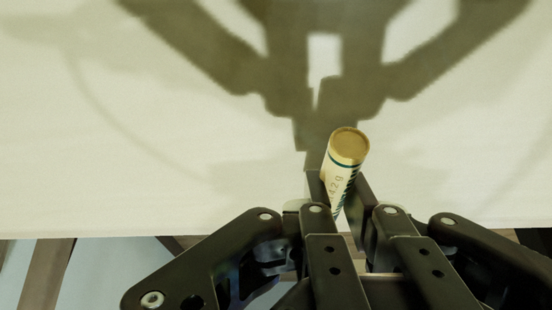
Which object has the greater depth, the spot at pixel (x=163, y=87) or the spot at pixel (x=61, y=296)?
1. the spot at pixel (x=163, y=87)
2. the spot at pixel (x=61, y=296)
2
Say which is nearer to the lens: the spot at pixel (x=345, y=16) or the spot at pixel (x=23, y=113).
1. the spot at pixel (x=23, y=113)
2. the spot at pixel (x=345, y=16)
2
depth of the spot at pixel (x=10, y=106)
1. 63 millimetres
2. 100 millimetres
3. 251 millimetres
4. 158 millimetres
4
